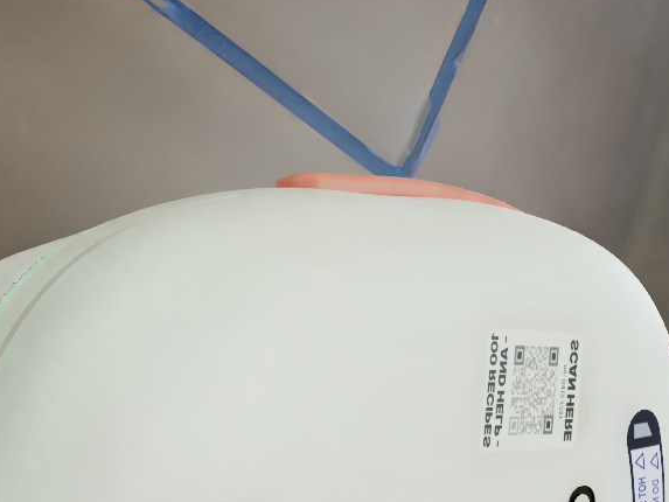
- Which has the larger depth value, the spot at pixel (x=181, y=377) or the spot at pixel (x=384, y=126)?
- The spot at pixel (x=384, y=126)
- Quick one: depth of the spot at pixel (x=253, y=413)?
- 0.127 meters
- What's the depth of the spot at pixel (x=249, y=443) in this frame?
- 0.126 meters
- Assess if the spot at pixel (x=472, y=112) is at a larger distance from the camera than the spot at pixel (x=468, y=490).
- Yes
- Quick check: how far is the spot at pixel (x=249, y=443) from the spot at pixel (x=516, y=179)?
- 0.335 meters
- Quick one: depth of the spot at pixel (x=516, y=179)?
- 0.434 meters
